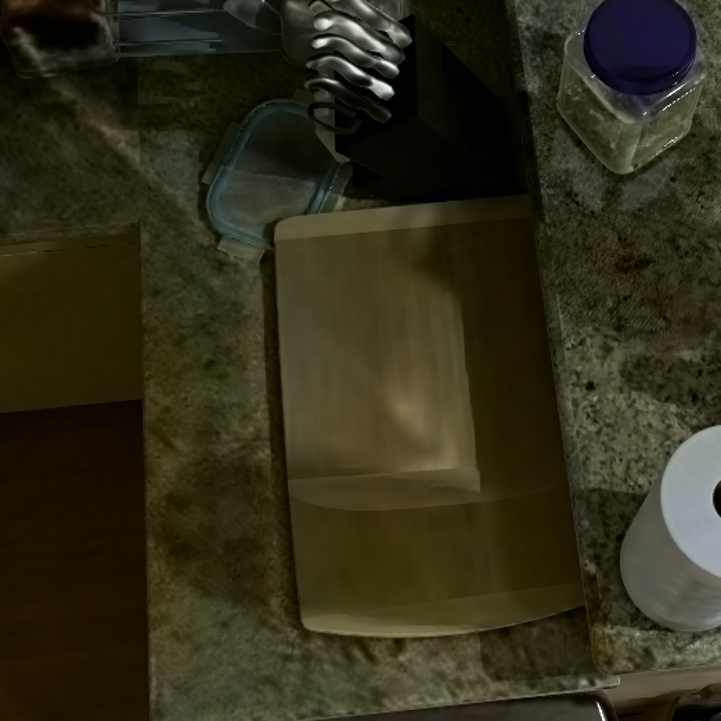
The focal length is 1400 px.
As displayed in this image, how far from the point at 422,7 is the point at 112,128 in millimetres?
415

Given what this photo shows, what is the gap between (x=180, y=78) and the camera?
1737 millimetres

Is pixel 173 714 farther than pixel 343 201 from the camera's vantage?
No

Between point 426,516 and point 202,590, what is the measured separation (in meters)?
0.252

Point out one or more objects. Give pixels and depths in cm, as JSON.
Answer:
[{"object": "white paper towel roll", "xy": [678, 537], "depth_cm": 113.0}, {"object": "knife block", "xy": [424, 145], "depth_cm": 152.8}]

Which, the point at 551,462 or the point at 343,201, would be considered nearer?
the point at 551,462

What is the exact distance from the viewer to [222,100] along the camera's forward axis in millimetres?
1724

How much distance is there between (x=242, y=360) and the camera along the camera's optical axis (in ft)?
5.294

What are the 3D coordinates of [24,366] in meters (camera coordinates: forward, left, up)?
(2.205, 0.519, -0.007)

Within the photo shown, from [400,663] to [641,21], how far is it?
2.341 ft

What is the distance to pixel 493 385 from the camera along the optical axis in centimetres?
156.8

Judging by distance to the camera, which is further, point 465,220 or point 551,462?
point 465,220

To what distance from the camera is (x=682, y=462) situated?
1149mm

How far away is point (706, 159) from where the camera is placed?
5.061 feet

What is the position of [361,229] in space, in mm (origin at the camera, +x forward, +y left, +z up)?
(1639, -2, 154)

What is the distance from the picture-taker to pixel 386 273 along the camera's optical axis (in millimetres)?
1619

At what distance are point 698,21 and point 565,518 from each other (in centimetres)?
59.7

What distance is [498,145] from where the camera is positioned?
164.3 cm
